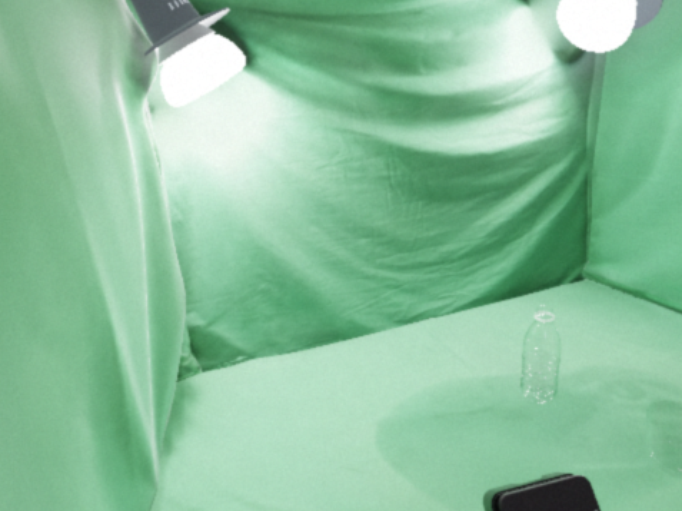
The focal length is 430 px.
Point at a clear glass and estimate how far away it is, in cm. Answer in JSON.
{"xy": [681, 432], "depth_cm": 64.3}
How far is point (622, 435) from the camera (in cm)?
68.2
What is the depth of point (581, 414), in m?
0.734
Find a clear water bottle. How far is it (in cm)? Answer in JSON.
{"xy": [544, 341], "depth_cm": 72.1}
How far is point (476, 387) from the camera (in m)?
0.828
